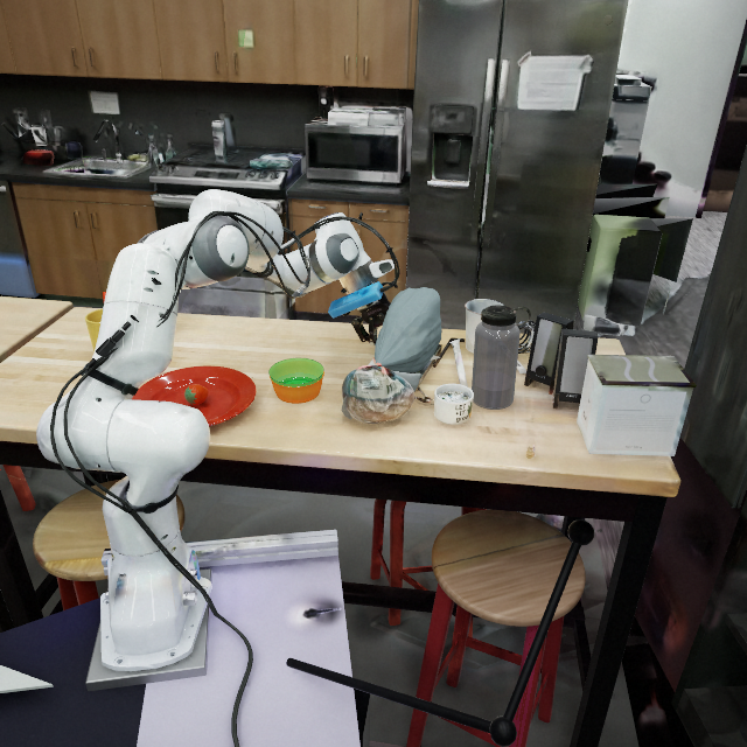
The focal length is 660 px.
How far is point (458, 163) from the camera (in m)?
3.285
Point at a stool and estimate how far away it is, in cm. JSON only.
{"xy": [469, 566], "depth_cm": 144.6}
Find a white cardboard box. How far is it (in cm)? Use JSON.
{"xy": [600, 413], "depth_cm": 123.1}
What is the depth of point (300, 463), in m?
1.298
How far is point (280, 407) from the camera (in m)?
1.419
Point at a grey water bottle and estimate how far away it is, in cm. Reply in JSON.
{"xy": [490, 365], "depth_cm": 136.4}
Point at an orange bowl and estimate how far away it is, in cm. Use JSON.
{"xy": [284, 391], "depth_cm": 141.3}
